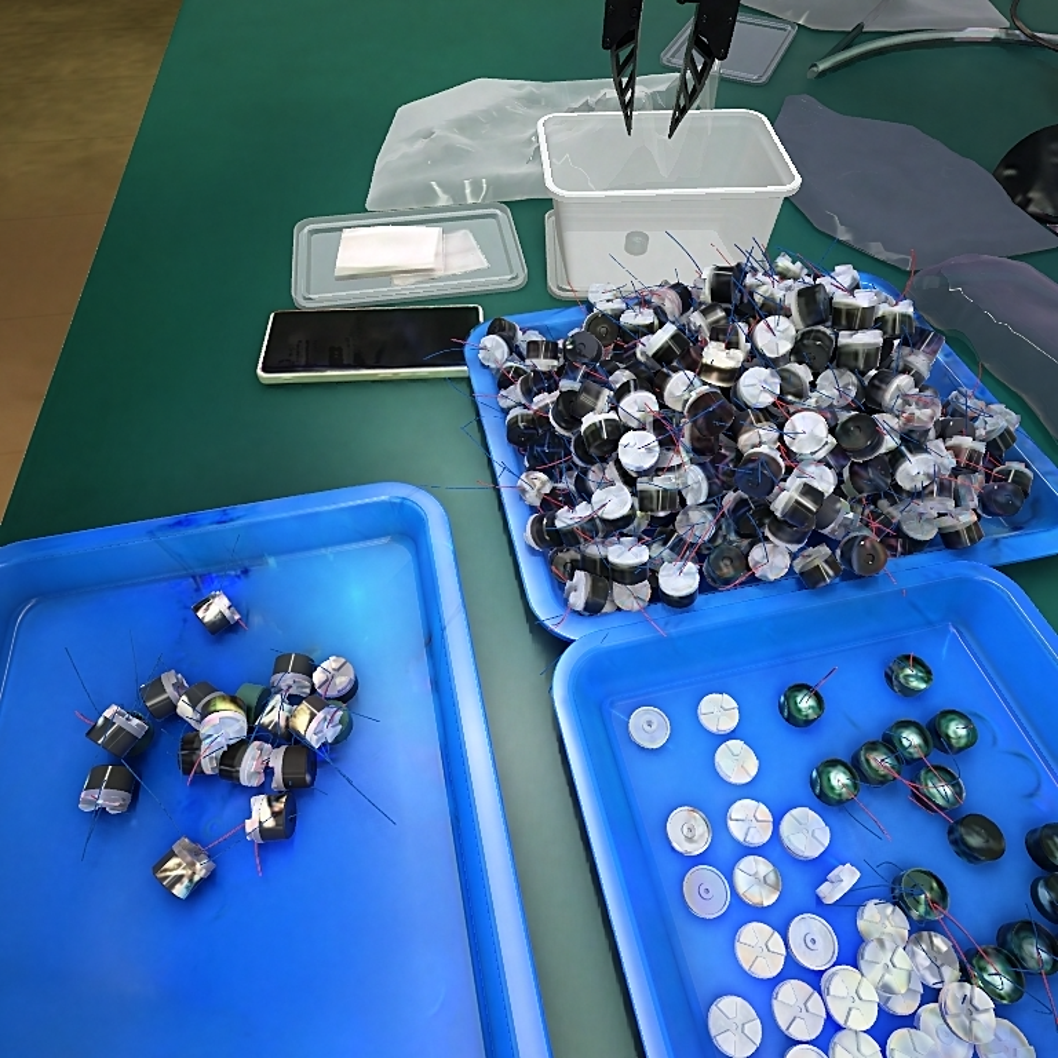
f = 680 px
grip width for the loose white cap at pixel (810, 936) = 0.021 meters
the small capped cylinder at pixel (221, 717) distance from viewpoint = 0.303 meters
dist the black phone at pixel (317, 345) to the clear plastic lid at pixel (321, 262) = 0.117 meters
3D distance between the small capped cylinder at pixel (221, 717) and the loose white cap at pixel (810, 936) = 0.270 meters
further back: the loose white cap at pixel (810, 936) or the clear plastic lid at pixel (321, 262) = the clear plastic lid
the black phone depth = 0.491 meters
